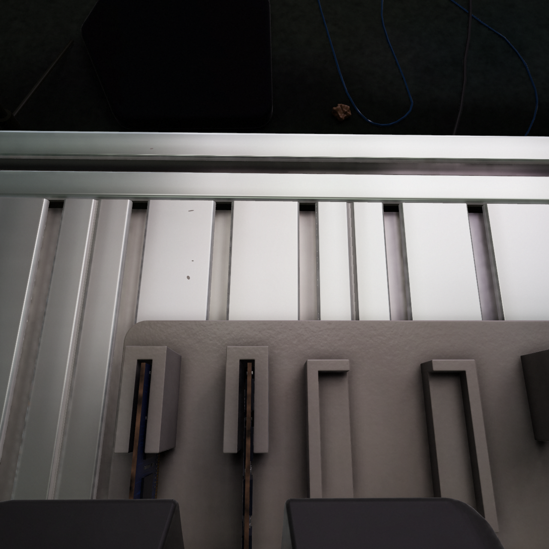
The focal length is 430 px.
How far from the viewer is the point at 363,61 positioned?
122.9 centimetres

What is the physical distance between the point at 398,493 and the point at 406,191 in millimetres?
131

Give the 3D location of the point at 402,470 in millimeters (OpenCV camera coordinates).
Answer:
(48, 74, 163)

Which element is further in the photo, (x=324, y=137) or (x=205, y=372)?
(x=324, y=137)

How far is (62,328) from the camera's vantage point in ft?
0.613

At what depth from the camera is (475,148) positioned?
0.215m

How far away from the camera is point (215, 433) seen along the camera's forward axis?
0.167 metres

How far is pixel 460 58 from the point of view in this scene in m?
1.232

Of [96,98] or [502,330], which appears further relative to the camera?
[96,98]

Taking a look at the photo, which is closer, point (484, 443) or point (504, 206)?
point (484, 443)

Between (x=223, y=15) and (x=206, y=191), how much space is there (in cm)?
122.3

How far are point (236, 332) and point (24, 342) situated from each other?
0.097 metres

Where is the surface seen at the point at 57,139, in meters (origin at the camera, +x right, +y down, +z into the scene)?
(-0.108, -0.067, 0.216)

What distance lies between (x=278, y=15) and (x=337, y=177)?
4.233ft

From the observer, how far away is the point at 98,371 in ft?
0.595

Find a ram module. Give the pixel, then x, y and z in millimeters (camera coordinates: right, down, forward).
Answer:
(246, 497), at (-8, 67, 131)

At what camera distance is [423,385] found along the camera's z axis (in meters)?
0.172

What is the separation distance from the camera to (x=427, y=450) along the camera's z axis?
0.165 meters
